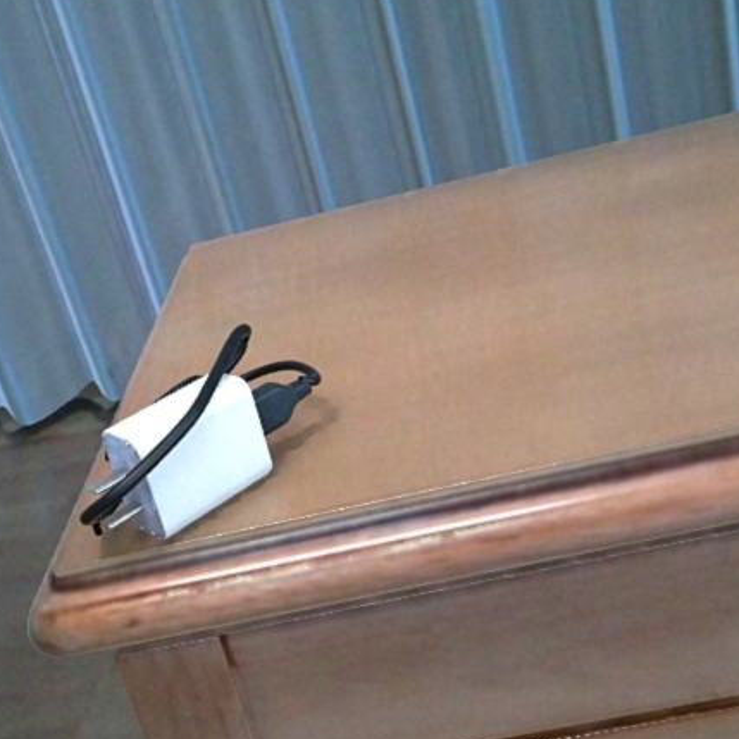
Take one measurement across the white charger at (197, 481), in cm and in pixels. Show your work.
Actual span ≈ 5.3 cm
Edges: (152, 535), (256, 411)
Span in pixels = √((256 - 152)² + (535 - 411)²) = 162 px
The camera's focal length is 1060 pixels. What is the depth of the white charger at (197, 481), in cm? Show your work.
Depth = focal length · actual span / span in pixels = 1060 · 5.3 / 162 = 34.7 cm
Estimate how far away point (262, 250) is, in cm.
64.3
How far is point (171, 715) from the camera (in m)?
0.358
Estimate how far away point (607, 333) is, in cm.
40.1
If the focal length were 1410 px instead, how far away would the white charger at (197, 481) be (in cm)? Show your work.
Depth = focal length · actual span / span in pixels = 1410 · 5.3 / 162 = 46.1 cm
